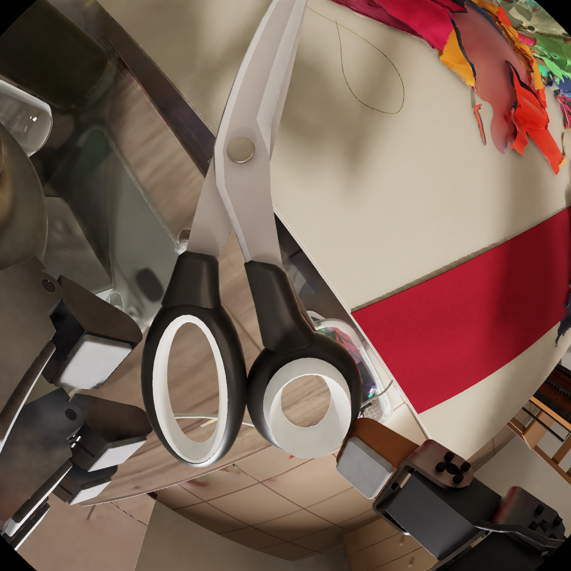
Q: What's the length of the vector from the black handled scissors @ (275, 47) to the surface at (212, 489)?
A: 185.1 centimetres
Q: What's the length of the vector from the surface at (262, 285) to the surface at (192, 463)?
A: 8.7 centimetres
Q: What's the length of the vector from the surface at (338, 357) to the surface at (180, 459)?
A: 8.3 centimetres
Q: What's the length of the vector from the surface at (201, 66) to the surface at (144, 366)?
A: 17.5 centimetres
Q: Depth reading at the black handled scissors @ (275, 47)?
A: 6.5 centimetres
